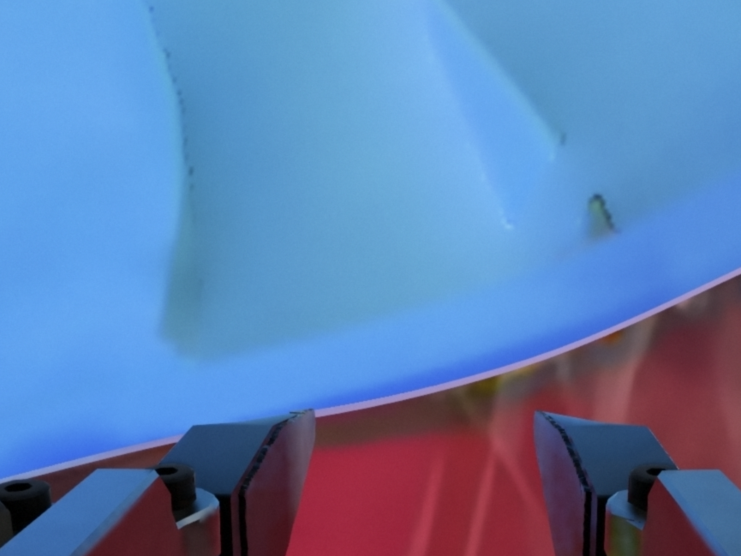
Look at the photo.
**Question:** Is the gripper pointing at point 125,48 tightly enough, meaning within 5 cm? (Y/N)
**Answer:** N

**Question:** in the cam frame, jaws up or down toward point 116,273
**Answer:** up

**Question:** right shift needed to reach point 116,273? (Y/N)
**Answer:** N

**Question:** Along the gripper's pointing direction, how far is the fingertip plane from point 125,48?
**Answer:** approximately 11.5 cm

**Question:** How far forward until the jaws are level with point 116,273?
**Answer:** approximately 9.5 cm

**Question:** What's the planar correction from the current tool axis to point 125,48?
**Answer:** left: 8.3 cm and up: 7.3 cm

